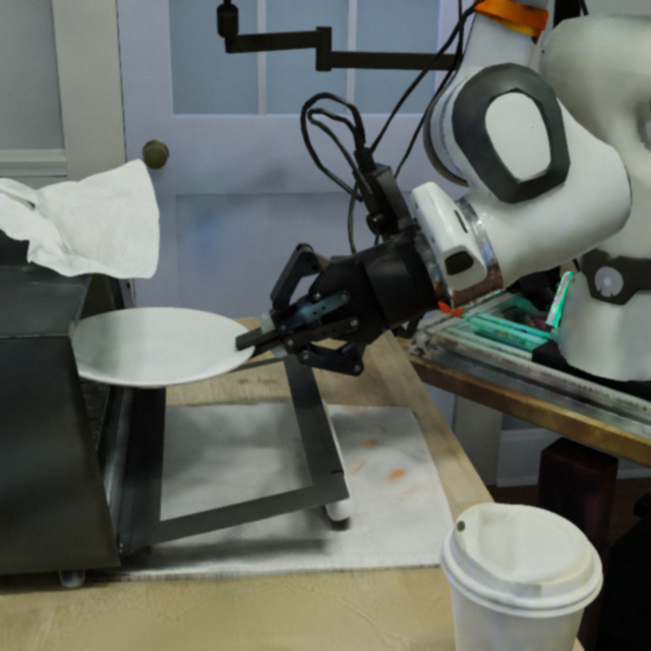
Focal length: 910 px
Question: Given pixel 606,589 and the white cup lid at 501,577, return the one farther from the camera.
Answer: pixel 606,589

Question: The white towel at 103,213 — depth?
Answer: 76.0cm

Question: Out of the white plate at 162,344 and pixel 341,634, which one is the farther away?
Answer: the white plate at 162,344

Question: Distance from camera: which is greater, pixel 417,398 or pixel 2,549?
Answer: pixel 417,398

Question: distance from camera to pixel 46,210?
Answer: 74.7cm

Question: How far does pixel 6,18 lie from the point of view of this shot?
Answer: 190.2cm

